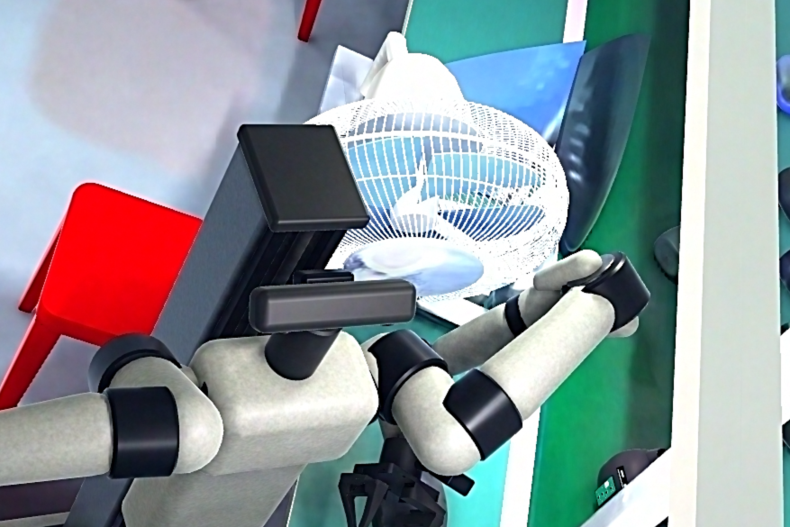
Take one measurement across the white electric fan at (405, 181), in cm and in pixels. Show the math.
Physical span ≈ 34.8 cm
Endpoints: (316, 116), (528, 272)
Span in the image = √((528 - 316)² + (272 - 116)²) = 263 px
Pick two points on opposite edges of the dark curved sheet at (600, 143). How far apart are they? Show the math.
Physical span ≈ 12.4 cm
Endpoints: (559, 133), (624, 150)
Span in the image = √((624 - 559)² + (150 - 133)²) = 67 px
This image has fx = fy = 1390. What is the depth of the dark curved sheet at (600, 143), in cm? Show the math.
Distance = focal length · physical span / span in the image = 1390 · 12.4 / 67 = 257.3 cm
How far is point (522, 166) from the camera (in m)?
1.719
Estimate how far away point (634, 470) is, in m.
2.003
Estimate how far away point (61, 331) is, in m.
2.215
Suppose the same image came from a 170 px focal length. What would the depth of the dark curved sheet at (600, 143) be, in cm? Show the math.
Distance = focal length · physical span / span in the image = 170 · 12.4 / 67 = 31.5 cm
